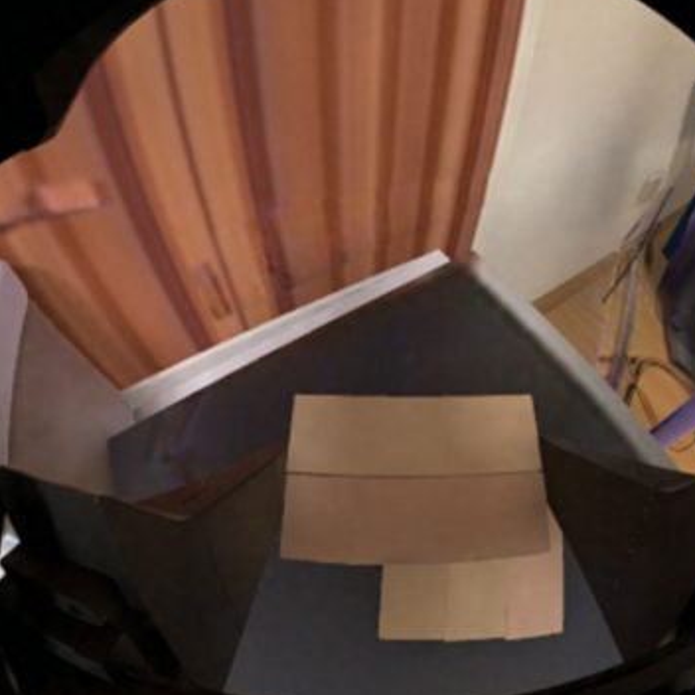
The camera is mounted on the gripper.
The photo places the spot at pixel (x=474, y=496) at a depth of 95 mm.
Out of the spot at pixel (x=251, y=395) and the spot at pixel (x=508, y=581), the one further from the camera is the spot at pixel (x=251, y=395).
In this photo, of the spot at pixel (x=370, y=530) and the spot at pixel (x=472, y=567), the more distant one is the spot at pixel (x=472, y=567).
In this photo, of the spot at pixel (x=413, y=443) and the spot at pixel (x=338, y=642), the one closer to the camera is the spot at pixel (x=413, y=443).
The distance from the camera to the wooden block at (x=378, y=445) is 105 mm.
